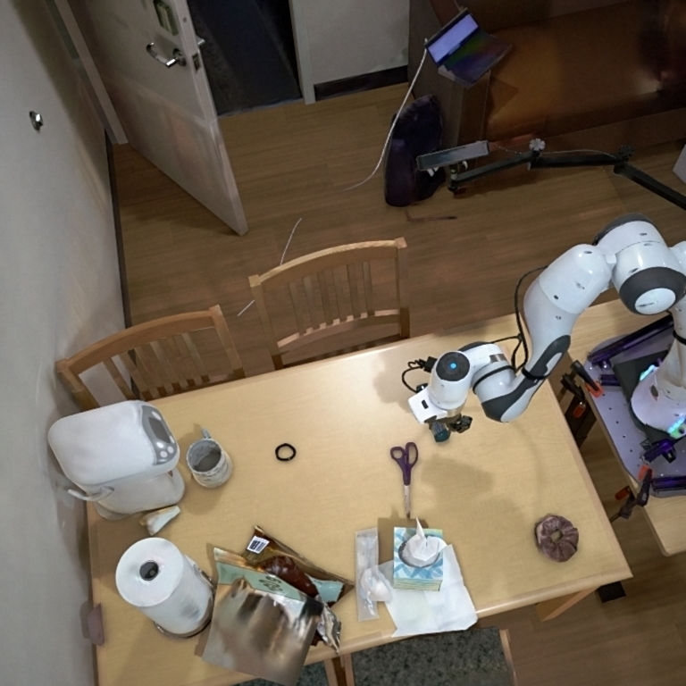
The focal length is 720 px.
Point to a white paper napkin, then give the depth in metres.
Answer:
[459,612], 1.671 metres

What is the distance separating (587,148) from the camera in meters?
3.165

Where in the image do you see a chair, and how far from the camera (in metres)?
[256,284], 2.039 metres

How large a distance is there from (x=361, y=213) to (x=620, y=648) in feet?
6.562

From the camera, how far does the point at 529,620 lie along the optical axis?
237.5 centimetres

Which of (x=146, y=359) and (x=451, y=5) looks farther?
(x=451, y=5)

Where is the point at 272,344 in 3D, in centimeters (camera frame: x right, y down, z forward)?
(-22.1, 0.4, 226.0)

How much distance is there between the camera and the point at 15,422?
1.601m

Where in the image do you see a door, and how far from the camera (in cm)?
[159, 34], 241.9 cm

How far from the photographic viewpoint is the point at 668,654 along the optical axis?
2.303 meters

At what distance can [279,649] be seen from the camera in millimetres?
1568

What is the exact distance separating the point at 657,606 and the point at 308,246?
1939 mm

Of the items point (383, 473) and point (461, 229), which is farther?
point (461, 229)

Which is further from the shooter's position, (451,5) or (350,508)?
(451,5)

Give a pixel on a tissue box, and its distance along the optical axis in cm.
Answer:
(407, 575), 159.3 cm

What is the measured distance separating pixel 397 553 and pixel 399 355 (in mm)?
590

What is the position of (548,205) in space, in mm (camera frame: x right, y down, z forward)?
(923, -614, 3209)

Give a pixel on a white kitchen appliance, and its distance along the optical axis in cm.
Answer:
[104, 442], 166.9 cm

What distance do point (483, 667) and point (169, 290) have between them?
197.1cm

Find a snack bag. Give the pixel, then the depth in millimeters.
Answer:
(255, 608), 1601 millimeters

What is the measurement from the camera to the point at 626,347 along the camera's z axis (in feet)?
6.326

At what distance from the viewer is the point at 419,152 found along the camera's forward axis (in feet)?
10.162

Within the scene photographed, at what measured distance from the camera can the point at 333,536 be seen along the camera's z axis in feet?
5.824
